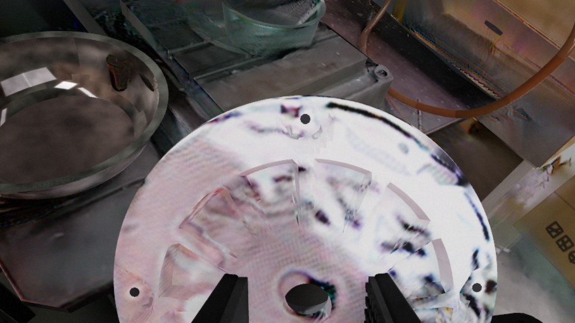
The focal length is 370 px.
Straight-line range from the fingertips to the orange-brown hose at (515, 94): 37 centimetres.
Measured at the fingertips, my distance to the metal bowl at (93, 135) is 38 centimetres.
